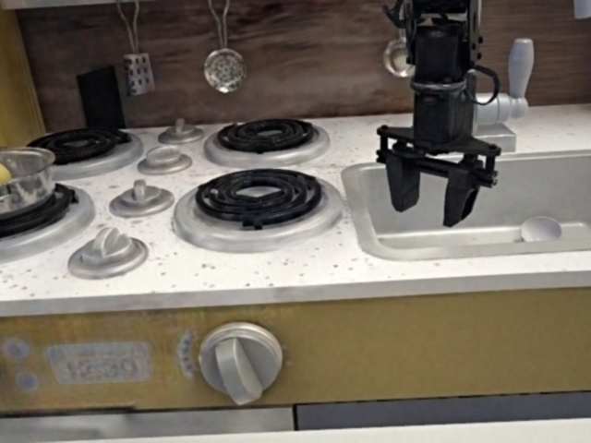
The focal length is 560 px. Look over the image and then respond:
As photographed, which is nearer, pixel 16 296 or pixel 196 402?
pixel 16 296

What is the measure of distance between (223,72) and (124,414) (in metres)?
0.376

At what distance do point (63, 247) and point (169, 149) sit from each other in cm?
17.5

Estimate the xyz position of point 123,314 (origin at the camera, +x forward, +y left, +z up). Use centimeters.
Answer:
(36.2, 11.1, -6.0)

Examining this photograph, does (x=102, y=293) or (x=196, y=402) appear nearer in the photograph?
(x=102, y=293)

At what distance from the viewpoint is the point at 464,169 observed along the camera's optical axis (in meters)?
0.410

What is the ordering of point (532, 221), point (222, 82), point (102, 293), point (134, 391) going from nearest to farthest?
point (102, 293) → point (134, 391) → point (532, 221) → point (222, 82)

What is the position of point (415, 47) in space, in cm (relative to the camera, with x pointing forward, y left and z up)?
(40.8, -8.7, 12.6)

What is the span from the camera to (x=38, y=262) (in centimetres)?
39.7

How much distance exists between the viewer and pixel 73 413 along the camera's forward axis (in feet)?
1.317

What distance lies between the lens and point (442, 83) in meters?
0.395

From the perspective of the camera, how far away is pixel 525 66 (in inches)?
20.74

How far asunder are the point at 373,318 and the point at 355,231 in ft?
0.244

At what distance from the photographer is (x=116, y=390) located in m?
0.390

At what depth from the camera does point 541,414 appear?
0.401m

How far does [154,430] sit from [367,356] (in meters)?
0.164

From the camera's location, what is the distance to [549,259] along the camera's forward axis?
361 mm
